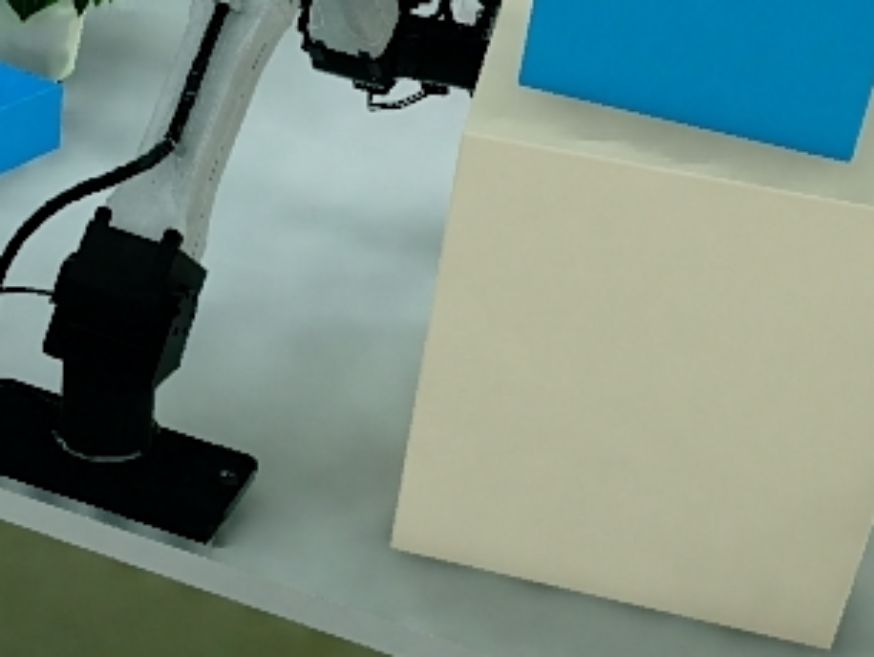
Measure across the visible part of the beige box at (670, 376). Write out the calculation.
Actual span ≈ 30.7 cm
Edges: (619, 601), (727, 135)
Span in pixels = √((727 - 619)² + (601 - 135)²) = 478 px
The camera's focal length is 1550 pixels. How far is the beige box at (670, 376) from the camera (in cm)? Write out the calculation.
Distance from the camera = focal length × actual span / span in pixels = 1550 × 30.7 / 478 = 99.6 cm
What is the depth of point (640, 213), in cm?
87.8
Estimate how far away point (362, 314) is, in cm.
128.5
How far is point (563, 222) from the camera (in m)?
0.891
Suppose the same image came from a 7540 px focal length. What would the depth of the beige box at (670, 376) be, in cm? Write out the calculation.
Distance from the camera = focal length × actual span / span in pixels = 7540 × 30.7 / 478 = 484.3 cm
